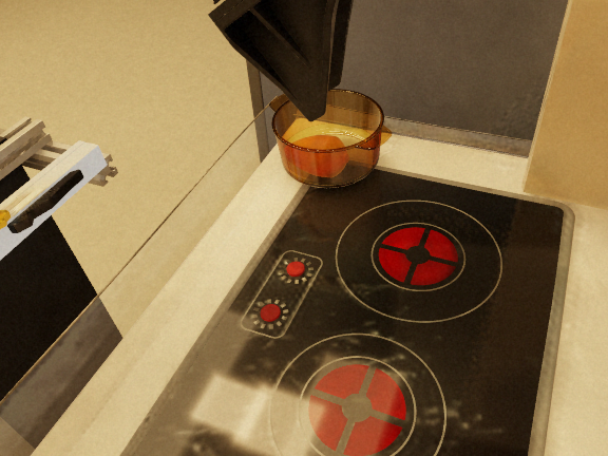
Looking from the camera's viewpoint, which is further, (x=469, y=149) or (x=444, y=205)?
(x=469, y=149)

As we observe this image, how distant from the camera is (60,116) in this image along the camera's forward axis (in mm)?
1851

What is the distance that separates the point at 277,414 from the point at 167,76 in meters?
1.902

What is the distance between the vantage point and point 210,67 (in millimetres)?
2019

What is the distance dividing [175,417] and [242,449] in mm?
41

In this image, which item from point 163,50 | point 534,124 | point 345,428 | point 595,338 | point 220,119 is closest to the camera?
point 345,428

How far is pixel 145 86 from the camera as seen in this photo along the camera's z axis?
6.416 feet

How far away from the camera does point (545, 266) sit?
32.9 centimetres

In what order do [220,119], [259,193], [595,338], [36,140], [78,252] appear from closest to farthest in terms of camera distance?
[595,338] < [259,193] < [36,140] < [78,252] < [220,119]

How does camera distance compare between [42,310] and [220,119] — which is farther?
[220,119]

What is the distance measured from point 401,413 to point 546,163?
8.07 inches

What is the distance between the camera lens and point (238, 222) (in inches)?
15.39

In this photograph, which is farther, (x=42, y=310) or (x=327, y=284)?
(x=42, y=310)

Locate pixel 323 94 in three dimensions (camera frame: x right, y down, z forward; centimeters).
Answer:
(1.2, -7.9, 31.5)

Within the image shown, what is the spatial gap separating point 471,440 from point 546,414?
0.137 feet

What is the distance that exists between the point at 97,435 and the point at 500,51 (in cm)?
47.8

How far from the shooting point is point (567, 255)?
1.093ft

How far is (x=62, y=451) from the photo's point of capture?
28.0 cm

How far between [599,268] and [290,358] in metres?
0.203

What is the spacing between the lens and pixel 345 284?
13.15 inches

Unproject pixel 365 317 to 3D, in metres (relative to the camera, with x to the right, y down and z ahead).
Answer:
(0.037, 0.053, 0.315)

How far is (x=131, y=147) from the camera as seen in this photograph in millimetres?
1682

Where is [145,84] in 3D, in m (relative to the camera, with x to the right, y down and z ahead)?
(-0.576, -0.520, 1.961)
